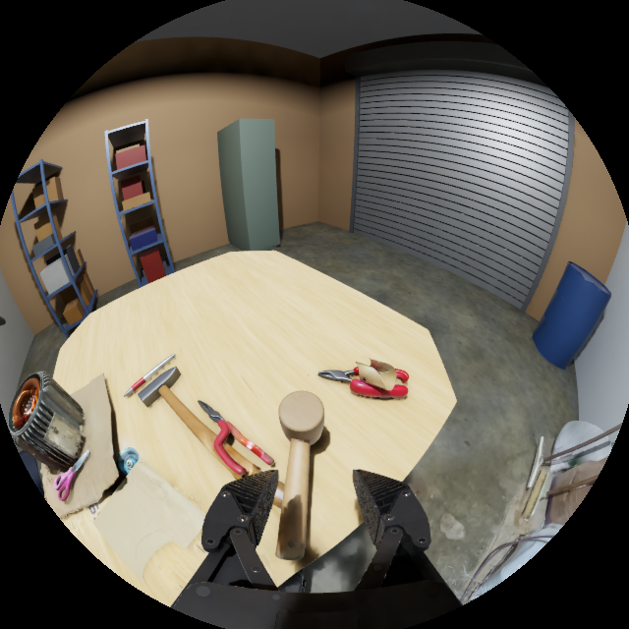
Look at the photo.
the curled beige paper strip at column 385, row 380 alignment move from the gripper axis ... Right 11.6 cm; up 4.4 cm
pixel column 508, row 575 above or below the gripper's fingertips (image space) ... Below
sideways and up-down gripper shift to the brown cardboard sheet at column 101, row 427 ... Left 38.4 cm; down 6.4 cm
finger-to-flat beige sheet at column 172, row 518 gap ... 24.5 cm
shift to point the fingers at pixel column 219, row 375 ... Left 17.7 cm; up 4.4 cm
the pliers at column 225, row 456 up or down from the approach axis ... Down
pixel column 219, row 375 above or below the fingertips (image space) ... Above
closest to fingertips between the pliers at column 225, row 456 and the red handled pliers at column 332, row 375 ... The pliers
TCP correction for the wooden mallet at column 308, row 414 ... Left 0.8 cm; up 2.4 cm
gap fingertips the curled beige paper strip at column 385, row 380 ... 23.0 cm
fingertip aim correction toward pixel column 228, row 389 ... Left 15.2 cm; up 2.4 cm
